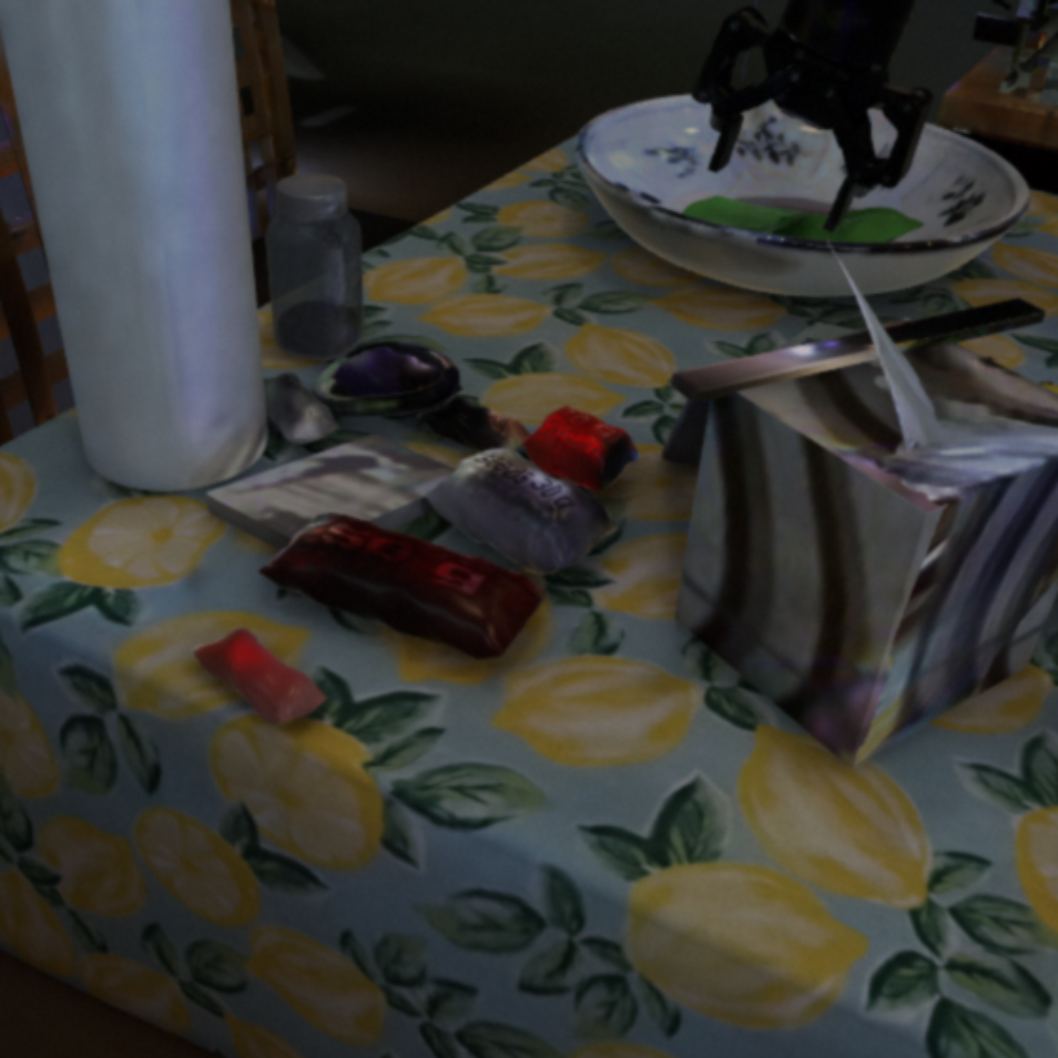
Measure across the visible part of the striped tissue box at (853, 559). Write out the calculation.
Real size ≈ 17.3 cm
Edges: (770, 700), (976, 353)
Apparent size = √((976 - 770)² + (700 - 353)²) = 404 px
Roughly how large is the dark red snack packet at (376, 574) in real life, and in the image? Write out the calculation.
Real size ≈ 11.7 cm
Edges: (289, 545), (525, 623)
Apparent size = √((525 - 289)² + (623 - 545)²) = 249 px
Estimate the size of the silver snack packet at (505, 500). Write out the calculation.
Real size ≈ 8.0 cm
Edges: (453, 471), (592, 550)
Apparent size = √((592 - 453)² + (550 - 471)²) = 160 px
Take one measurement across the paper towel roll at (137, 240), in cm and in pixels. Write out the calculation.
Real size ≈ 9.6 cm
Edges: (44, 249), (249, 231)
Apparent size = √((249 - 44)² + (249 - 231)²) = 206 px
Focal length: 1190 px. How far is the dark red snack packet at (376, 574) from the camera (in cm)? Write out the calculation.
Distance = focal length × real size / apparent size = 1190 × 11.7 / 249 = 55.9 cm
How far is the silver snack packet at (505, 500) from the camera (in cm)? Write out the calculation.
Distance = focal length × real size / apparent size = 1190 × 8.0 / 160 = 59.5 cm
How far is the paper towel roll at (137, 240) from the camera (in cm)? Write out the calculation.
Distance = focal length × real size / apparent size = 1190 × 9.6 / 206 = 55.5 cm
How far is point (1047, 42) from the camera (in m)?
1.172
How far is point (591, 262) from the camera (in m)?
0.899
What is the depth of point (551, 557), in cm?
55.9
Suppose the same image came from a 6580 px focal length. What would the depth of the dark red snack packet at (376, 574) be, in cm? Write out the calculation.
Distance = focal length × real size / apparent size = 6580 × 11.7 / 249 = 309.2 cm
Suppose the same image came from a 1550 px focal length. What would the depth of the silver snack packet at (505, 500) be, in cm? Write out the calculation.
Distance = focal length × real size / apparent size = 1550 × 8.0 / 160 = 77.5 cm
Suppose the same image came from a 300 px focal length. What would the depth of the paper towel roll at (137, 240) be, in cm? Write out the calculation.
Distance = focal length × real size / apparent size = 300 × 9.6 / 206 = 14.0 cm
